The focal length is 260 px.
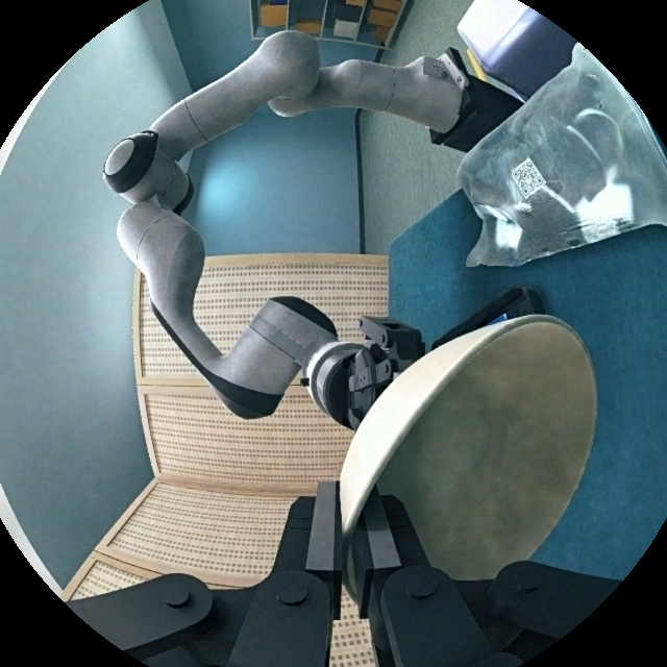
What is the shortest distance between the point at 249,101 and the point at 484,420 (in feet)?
1.754

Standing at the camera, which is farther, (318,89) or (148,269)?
(318,89)

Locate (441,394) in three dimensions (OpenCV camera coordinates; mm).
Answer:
(48, 27, 108)

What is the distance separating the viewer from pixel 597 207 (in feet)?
0.433

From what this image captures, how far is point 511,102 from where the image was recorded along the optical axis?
32.7 centimetres

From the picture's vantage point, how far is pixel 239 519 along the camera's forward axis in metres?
0.745

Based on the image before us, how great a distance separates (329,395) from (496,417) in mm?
145

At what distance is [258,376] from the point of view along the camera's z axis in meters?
0.311

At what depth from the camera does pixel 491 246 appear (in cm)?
33.0

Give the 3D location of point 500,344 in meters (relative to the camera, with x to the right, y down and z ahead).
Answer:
(0.064, 0.004, 0.086)

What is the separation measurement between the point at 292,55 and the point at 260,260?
0.735m

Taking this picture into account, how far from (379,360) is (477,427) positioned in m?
0.106

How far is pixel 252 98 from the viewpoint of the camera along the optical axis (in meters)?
0.307

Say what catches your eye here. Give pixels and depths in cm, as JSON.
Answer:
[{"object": "clear plastic bag", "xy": [513, 180], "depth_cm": 21.9}]

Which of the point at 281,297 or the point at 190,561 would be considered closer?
the point at 281,297

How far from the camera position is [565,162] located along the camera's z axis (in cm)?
14.7

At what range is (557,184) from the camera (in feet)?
0.542

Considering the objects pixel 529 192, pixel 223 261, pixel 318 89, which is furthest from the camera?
pixel 223 261
